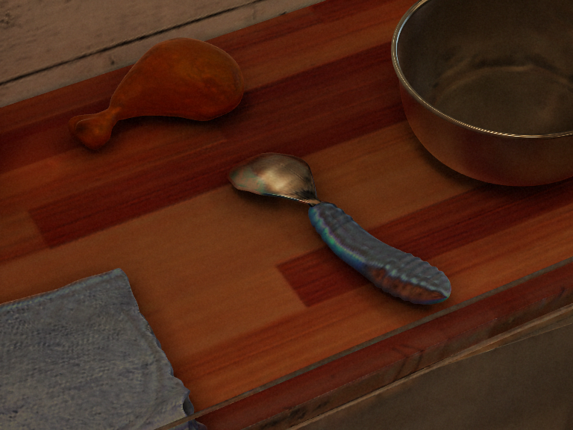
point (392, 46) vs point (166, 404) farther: point (392, 46)
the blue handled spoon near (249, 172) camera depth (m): 0.75
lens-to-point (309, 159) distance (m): 0.78
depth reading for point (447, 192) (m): 0.76
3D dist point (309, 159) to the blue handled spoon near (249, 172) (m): 0.04
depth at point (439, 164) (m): 0.77
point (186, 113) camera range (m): 0.79
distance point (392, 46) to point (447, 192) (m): 0.07
